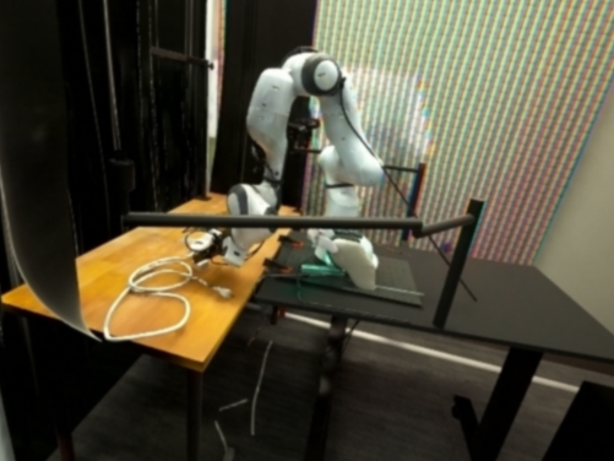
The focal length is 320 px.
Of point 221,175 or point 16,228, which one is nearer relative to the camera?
point 16,228

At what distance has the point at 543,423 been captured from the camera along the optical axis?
66.00 inches

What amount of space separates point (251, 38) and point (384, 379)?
1.91m

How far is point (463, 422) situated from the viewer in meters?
1.48

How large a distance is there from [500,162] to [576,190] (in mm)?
429

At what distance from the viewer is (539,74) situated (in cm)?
151.8

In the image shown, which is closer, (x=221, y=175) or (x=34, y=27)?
(x=34, y=27)

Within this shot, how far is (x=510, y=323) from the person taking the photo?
101.6cm

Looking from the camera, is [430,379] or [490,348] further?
[490,348]

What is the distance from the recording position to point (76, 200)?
3.434 ft

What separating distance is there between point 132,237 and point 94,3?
802 mm

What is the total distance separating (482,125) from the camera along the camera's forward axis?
5.367 ft

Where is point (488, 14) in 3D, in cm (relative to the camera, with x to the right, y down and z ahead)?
(81.4, -98.5, 144.6)

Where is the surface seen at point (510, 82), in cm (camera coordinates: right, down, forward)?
(95.5, -70.7, 154.6)

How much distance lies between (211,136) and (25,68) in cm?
155.4

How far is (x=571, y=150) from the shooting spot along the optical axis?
5.350 feet

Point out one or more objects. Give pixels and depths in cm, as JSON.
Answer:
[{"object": "white power cord", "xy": [223, 293], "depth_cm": 92.4}]

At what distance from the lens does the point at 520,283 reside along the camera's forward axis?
127.3 cm
